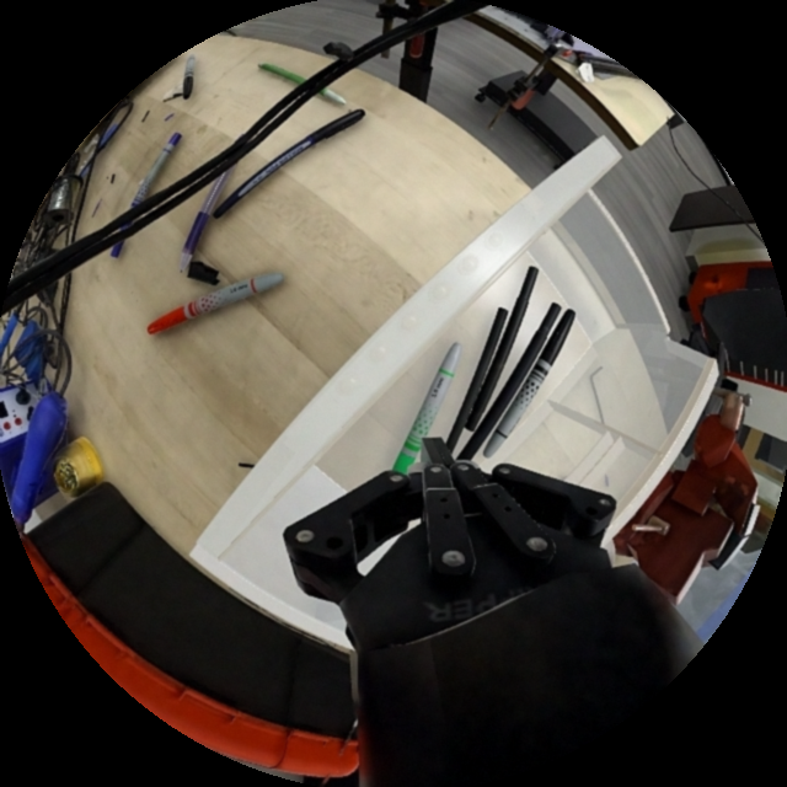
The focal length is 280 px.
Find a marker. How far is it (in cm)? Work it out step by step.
Position in the image: (450, 357)
Edge pixels: (407, 456), (459, 343)
Apparent size = √((459 - 407)² + (456 - 343)²) = 124 px
Real size ≈ 8.6 cm
Distance = focal length × real size / apparent size = 280 × 8.6 / 124 = 19.4 cm
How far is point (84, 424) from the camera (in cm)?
18.7
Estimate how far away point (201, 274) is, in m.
0.164
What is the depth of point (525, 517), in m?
0.075
